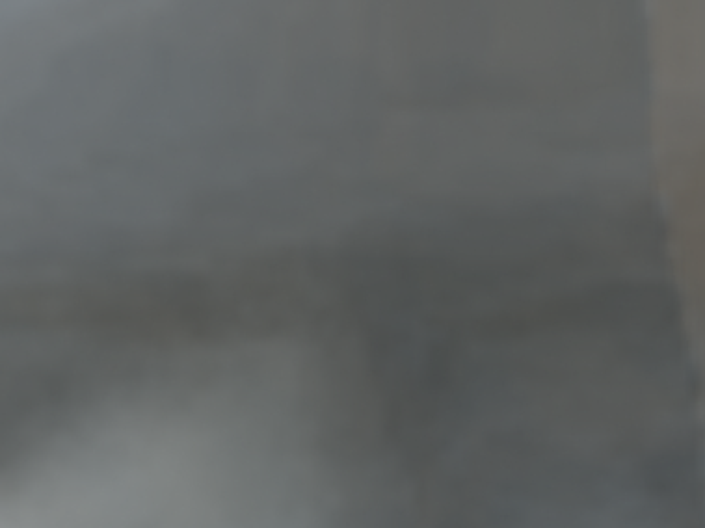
Input: Check: the surface at (x=172, y=144) nearer than 9 centimeters to camera?
1) Yes 2) No
Output: 1
Input: Depth reading at the surface at (x=198, y=17)?
1) 5 centimeters 2) 3 centimeters 3) 9 centimeters 4) 17 centimeters
Output: 1
Input: The surface at (x=438, y=302): less than 2 centimeters from camera?
1) Yes 2) No
Output: 2
Input: How far off is the surface at (x=324, y=523) from whoever took this picture (cm)? Round it.
Output: 5 centimeters
Input: Along the viewing direction, how far away is the surface at (x=400, y=12)?
1) 8 centimeters 2) 14 centimeters 3) 5 centimeters
Output: 3
Input: How far is the surface at (x=438, y=268) from where the picture was taken?
1) 5 centimeters 2) 2 centimeters 3) 11 centimeters 4) 1 centimeter
Output: 1
